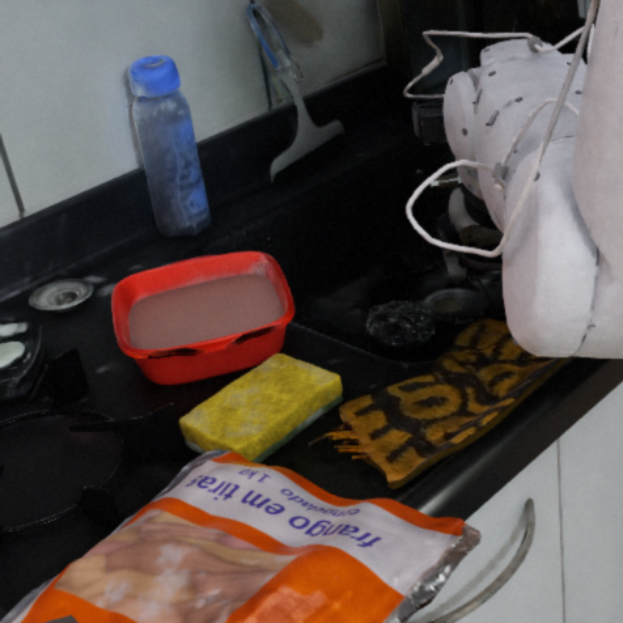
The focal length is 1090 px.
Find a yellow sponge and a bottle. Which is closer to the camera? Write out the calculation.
Yellow sponge: pixel (284, 395), depth ≈ 77.7 cm
Bottle: pixel (179, 173), depth ≈ 103.8 cm
Depths: 77.7 < 103.8
Closer to the camera: yellow sponge
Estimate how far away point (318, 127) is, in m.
1.19
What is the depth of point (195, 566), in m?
0.59
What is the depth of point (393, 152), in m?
1.23
